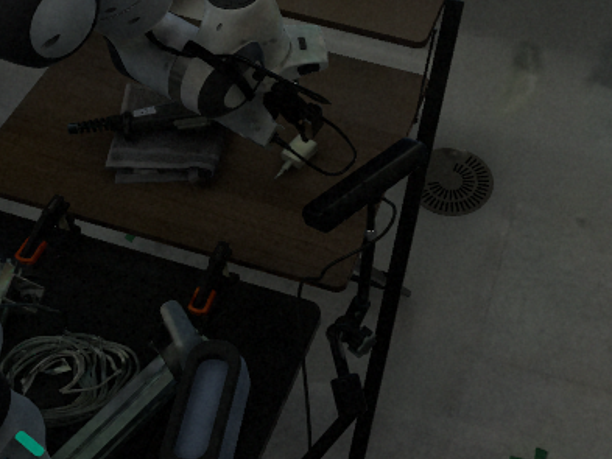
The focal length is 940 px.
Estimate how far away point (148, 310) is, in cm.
130.5
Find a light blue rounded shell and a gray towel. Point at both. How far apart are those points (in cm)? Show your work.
Light blue rounded shell: at (204, 450), depth ≈ 110.3 cm
Gray towel: at (145, 153), depth ≈ 147.9 cm
Offset in the image plane ≈ 38.4 cm
Depth offset = 147.9 - 110.3 = 37.6 cm
Straight-line distance = √(offset in the image plane² + depth offset²) = √(38.4² + 37.6²) = 53.7 cm
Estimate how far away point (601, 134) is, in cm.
252.5
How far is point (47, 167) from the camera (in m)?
1.476
